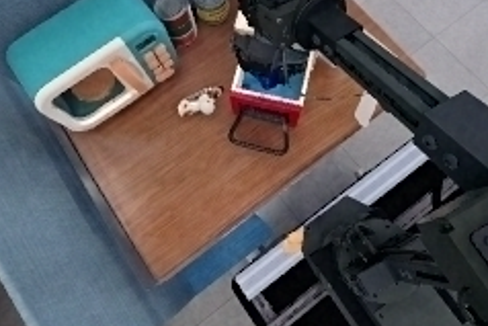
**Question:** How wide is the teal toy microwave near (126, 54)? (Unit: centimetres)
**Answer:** The teal toy microwave near (126, 54): about 20.9 cm.

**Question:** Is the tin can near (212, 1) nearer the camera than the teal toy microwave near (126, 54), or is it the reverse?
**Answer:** The teal toy microwave sits closer.

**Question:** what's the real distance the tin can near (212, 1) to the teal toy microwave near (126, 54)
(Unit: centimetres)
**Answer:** About 20.0 cm.

